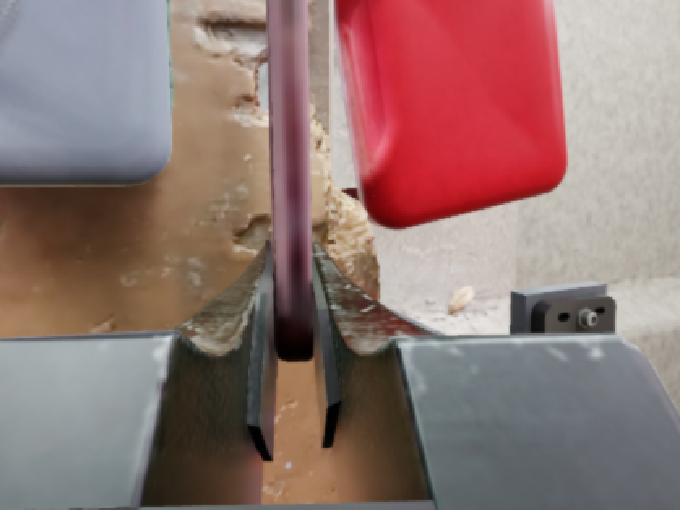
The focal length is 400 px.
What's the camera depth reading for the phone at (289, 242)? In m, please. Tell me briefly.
0.10 m or so.
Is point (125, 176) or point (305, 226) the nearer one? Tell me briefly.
Point (125, 176) is closer to the camera.
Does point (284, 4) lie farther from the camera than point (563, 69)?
no
